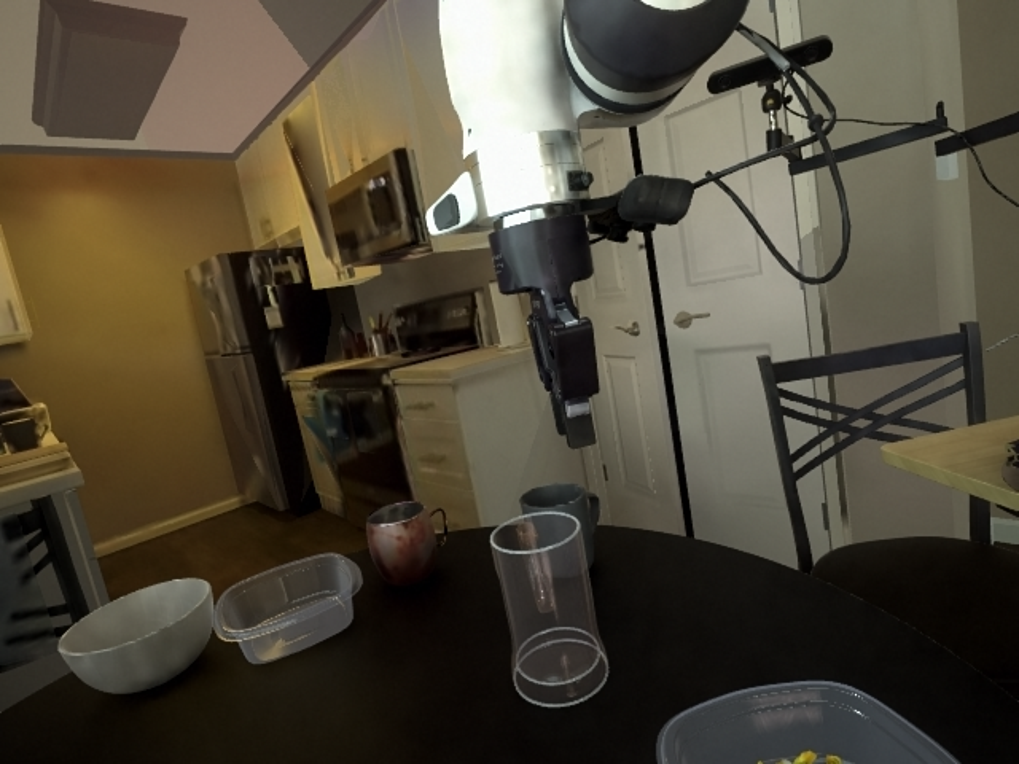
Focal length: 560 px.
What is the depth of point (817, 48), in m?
0.814
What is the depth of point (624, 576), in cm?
71.0
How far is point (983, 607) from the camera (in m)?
0.955
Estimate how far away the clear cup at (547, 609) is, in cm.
52.8
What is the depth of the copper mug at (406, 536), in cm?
82.0
